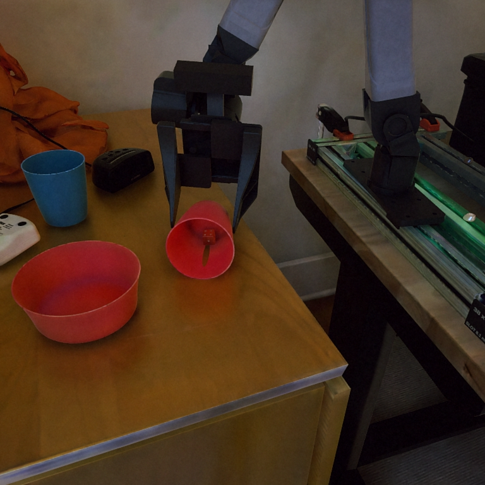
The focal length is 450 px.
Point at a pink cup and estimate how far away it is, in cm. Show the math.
Position in the image: (177, 248)
Endpoints: (180, 272), (228, 213)
Span in pixels = √((228 − 180)² + (272 − 213)²) = 76 px
True span ≈ 9.2 cm
Distance from the camera = focal length × true span ÷ span in pixels = 450 × 9.2 ÷ 76 = 54.5 cm
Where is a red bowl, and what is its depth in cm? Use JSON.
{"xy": [84, 276], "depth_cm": 50.0}
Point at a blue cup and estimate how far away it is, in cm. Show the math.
Position in the image: (69, 206)
Endpoints: (51, 150), (58, 226)
Span in pixels = √((58 − 51)² + (226 − 150)²) = 76 px
True span ≈ 10.4 cm
Distance from the camera = focal length × true span ÷ span in pixels = 450 × 10.4 ÷ 76 = 61.6 cm
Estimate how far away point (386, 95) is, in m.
0.571
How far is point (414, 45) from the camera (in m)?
1.250
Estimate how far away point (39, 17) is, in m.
0.912
